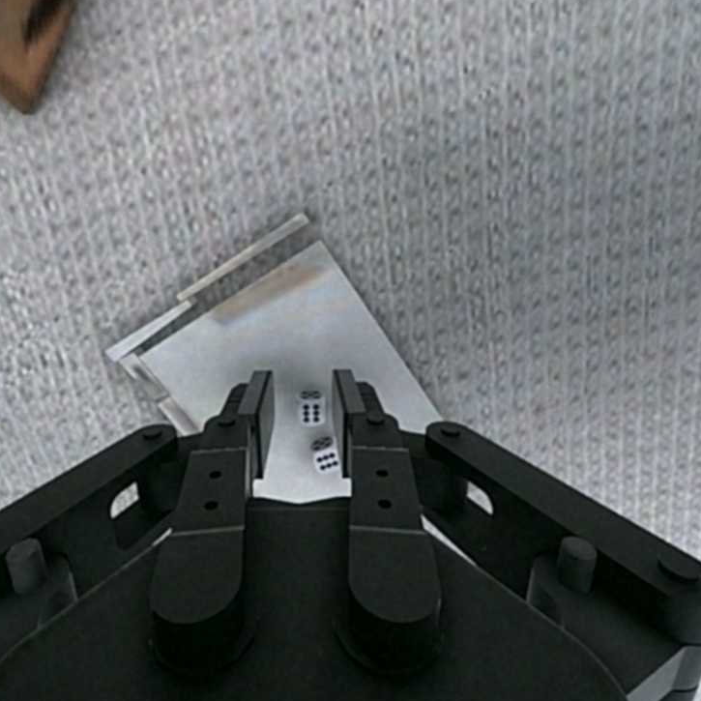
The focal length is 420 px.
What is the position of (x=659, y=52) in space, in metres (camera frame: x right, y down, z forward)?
(0.108, -0.106, 0.161)

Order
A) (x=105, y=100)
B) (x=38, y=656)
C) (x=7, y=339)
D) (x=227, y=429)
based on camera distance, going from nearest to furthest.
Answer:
(x=38, y=656) < (x=227, y=429) < (x=105, y=100) < (x=7, y=339)

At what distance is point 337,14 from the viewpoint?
0.473ft

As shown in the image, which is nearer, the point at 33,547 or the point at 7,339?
the point at 33,547

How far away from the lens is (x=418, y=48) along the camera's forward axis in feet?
0.494

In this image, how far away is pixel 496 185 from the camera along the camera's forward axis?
16.9 cm

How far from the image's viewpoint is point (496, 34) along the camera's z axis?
152 mm

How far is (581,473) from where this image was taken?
21.5 cm

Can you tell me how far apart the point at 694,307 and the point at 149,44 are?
239 millimetres

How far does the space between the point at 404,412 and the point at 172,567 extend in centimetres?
14.3

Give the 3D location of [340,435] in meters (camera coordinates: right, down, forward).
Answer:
(-0.004, 0.026, 0.129)

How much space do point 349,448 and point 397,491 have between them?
0.138ft

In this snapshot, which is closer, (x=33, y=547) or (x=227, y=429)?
(x=33, y=547)

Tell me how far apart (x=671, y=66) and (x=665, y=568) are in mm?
175

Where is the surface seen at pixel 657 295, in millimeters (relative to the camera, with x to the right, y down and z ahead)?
(124, -23, 190)

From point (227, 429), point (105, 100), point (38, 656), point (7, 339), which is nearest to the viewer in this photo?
point (38, 656)

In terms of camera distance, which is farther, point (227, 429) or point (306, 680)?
point (227, 429)

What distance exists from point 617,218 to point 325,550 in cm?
17.4

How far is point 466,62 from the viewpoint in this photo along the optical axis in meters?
0.154

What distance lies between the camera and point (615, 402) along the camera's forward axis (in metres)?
0.205

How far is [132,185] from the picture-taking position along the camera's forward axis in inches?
6.03

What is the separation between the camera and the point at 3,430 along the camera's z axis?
17.9 cm

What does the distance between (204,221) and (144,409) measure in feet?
0.293
